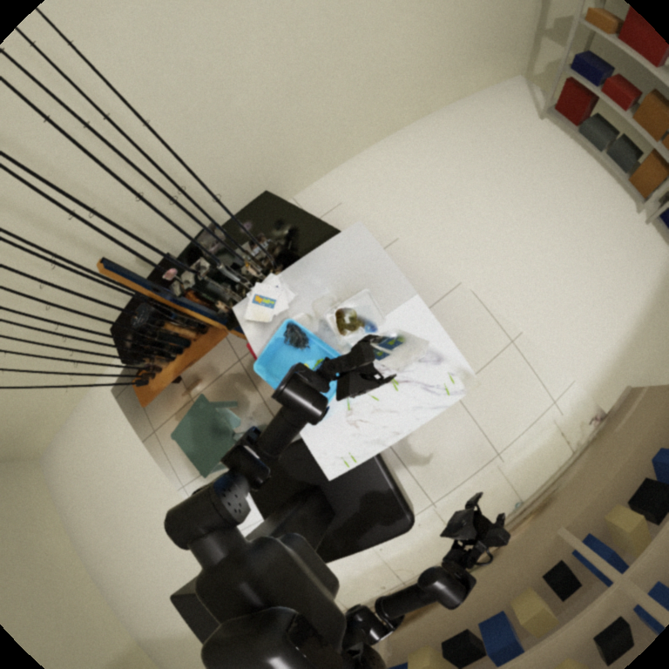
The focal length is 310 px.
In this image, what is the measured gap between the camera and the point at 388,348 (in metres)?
1.01

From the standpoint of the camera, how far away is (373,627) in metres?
0.55

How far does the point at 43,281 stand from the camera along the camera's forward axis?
540 mm

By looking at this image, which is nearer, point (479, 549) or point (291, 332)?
point (479, 549)

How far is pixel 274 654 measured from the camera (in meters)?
0.20

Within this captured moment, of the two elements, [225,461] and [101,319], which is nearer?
[225,461]

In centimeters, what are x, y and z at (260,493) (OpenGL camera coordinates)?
(-32.9, -70.2, -119.5)

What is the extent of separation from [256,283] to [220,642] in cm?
110.6

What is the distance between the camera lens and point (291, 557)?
461mm

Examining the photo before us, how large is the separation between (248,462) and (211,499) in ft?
1.00

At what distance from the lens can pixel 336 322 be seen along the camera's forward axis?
1.03 m

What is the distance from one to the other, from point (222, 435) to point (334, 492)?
537 millimetres

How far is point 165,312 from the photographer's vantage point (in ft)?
3.30

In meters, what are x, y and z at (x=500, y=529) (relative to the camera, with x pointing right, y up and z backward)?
(0.398, -0.467, -0.552)

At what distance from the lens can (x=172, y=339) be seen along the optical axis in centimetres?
115.6

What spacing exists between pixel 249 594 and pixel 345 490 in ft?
2.78

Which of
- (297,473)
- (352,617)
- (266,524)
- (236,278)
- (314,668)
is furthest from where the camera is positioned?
(297,473)
